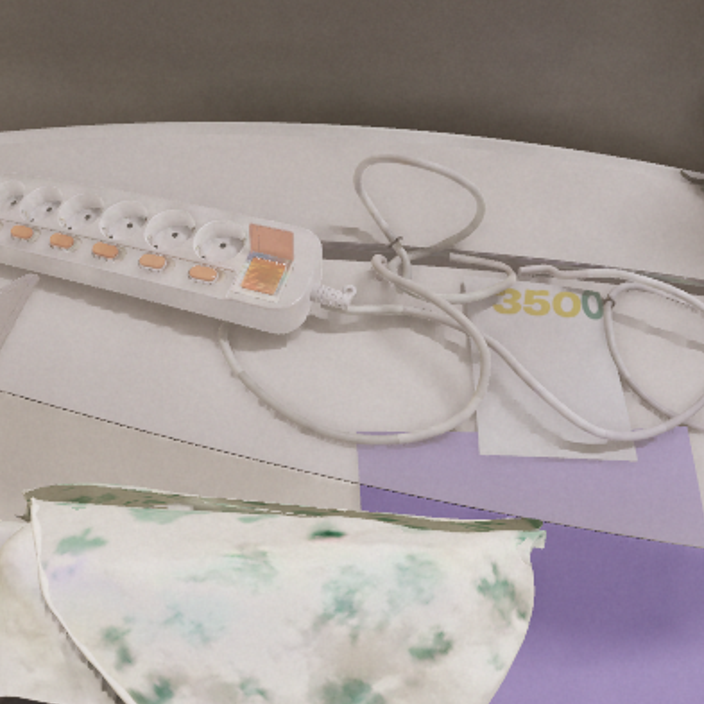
how far away is the transparent screen seen at <233, 54> from the camera in this shot
It's about 185 mm away.
Between the transparent screen seen at <233, 54> and the spot at pixel <17, 656>, how far is it?
My estimate is 176 mm.
From the camera's point of view, is the spot at pixel <122, 445> more than 800 mm away? Return a boolean.
False
How far does the camera sit from the spot at pixel <147, 615>?
About 115 mm.
Can you measure the spot at pixel <266, 663> to the spot at pixel <147, 615>?
About 26 mm, straight-line.
Checking: how far is the spot at pixel <337, 570> from my camera right now?
Depth: 125 mm.
Please determine how far apart the spot at pixel <94, 622> and the spot at pixel <110, 647> are.
Somewhere around 6 mm.
the depth at the spot at pixel <94, 622>?
The spot at pixel <94, 622> sits about 114 mm away.
